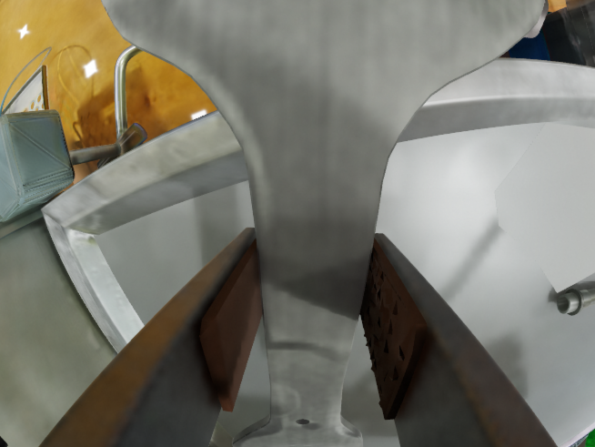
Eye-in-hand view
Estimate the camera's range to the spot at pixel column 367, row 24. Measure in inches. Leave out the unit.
1.8
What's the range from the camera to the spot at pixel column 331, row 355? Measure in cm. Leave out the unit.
8.7
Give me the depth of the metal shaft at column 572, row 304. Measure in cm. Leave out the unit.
16.7
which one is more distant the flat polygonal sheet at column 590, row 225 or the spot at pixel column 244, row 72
flat polygonal sheet at column 590, row 225
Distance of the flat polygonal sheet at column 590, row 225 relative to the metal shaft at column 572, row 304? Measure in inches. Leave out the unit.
3.3
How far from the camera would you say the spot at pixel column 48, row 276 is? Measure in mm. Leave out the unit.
178
